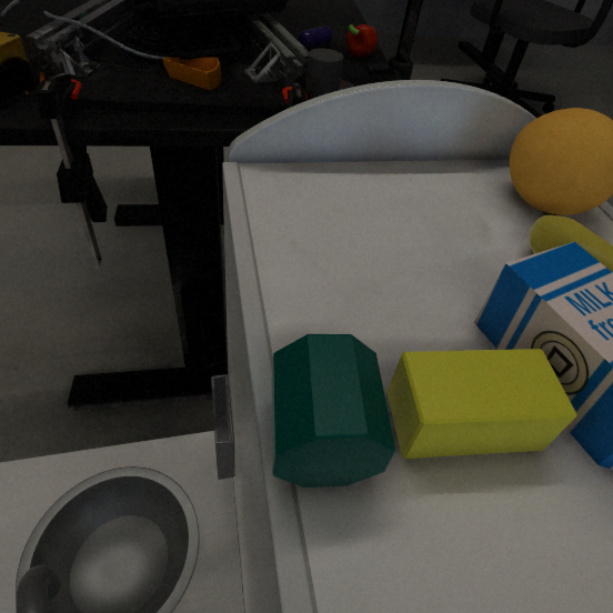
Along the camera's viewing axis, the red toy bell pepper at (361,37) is 70.2 centimeters out.
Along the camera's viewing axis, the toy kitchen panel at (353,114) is 28.9 centimeters out.
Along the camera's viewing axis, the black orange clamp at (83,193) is 55.1 centimeters out.
